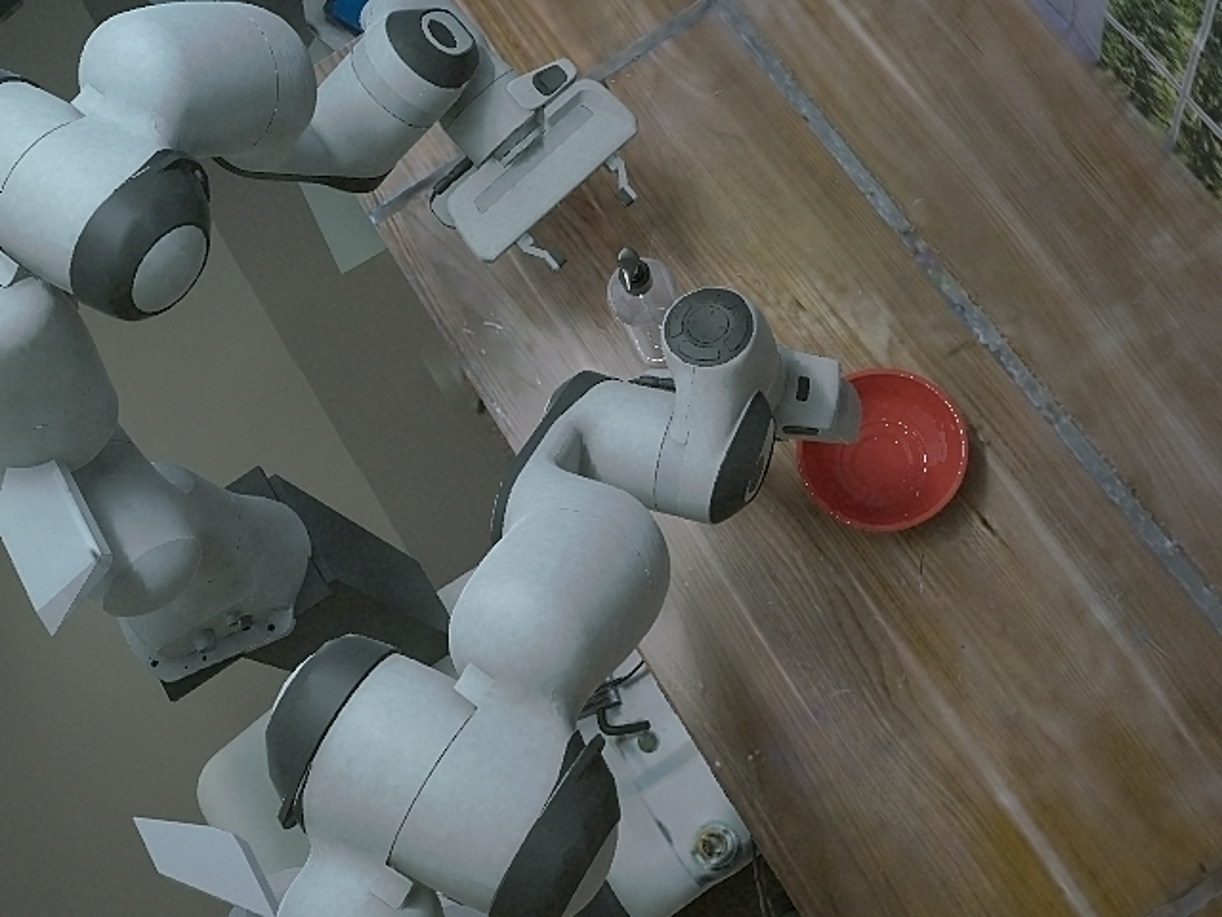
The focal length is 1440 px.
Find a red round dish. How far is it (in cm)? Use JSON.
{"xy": [902, 461], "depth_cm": 144.0}
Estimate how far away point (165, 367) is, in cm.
260.6
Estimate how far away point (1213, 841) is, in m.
1.300
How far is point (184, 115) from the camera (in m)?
0.976
